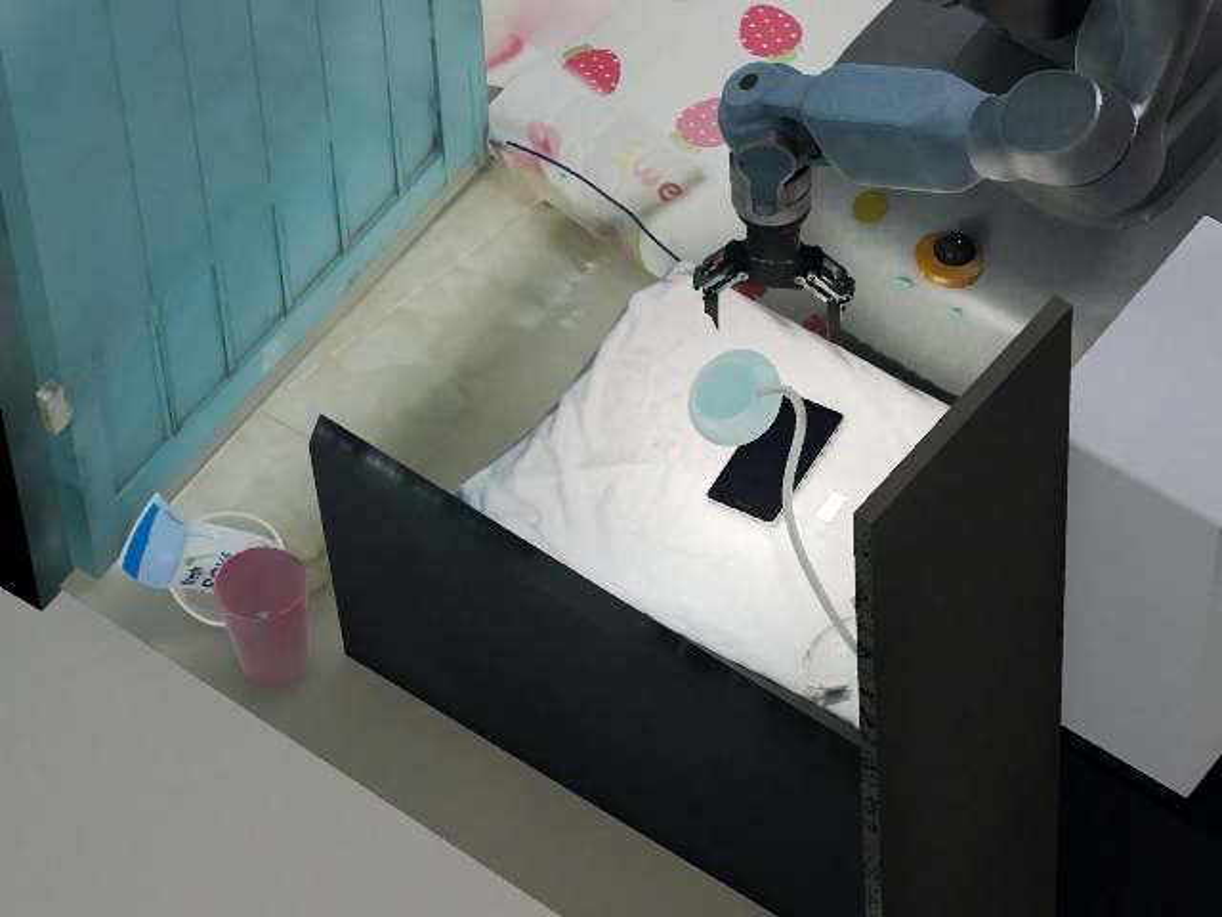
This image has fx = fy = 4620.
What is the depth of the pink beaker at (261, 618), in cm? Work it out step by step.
True size: about 15.0 cm
Endpoints: (258, 544), (264, 685)
Size in pixels = sqrt((264 - 258)^2 + (685 - 544)^2) = 141 px
Distance from the camera = focal length * true size / size in pixels = 4620 * 15.0 / 141 = 491.5 cm
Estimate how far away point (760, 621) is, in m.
4.388
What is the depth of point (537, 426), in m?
4.552
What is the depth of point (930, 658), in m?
3.826
